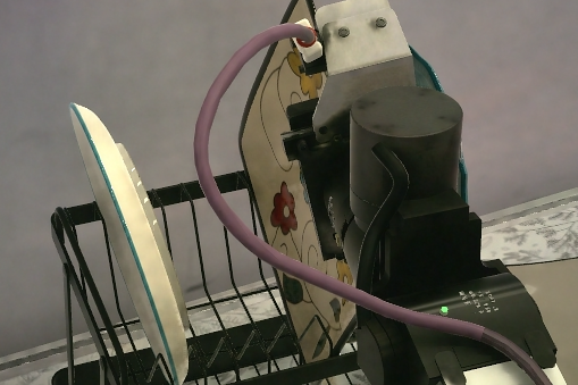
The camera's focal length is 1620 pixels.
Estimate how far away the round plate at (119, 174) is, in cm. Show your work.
Real size ~ 18.3 cm
Edges: (89, 110), (186, 375)
Size in the image = sqrt((186 - 89)**2 + (375 - 110)**2) = 282 px
Depth = focal length * real size / size in the image = 1620 * 18.3 / 282 = 105.1 cm
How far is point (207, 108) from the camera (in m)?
0.729
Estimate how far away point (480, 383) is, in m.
0.760
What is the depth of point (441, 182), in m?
0.820
